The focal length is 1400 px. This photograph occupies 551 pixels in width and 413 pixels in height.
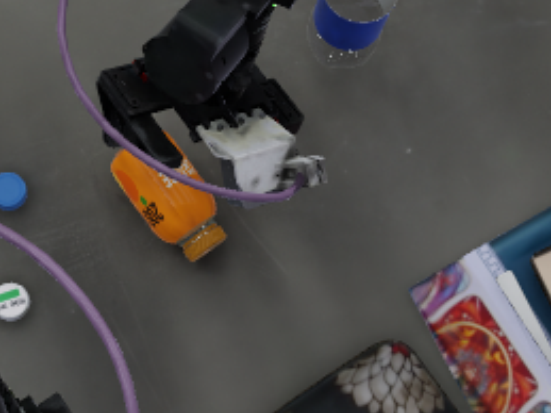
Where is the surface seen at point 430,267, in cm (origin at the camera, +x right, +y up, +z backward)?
(14.3, -5.6, -128.5)

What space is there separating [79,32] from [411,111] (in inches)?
12.54

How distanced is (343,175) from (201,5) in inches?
14.29

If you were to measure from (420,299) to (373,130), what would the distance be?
6.46 inches

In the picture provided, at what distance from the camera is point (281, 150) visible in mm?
1065

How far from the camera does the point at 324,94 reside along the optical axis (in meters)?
1.315

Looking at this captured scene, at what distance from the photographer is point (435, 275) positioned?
1.281 m

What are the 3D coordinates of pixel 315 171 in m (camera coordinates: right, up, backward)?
(0.031, 0.027, -1.067)

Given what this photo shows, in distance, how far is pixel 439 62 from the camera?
1332mm

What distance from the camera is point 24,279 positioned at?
125.2 centimetres

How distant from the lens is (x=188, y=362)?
124.7cm

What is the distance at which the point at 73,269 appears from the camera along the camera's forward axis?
1257mm

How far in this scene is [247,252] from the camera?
4.181 ft

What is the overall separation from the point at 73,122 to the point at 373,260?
0.303 meters
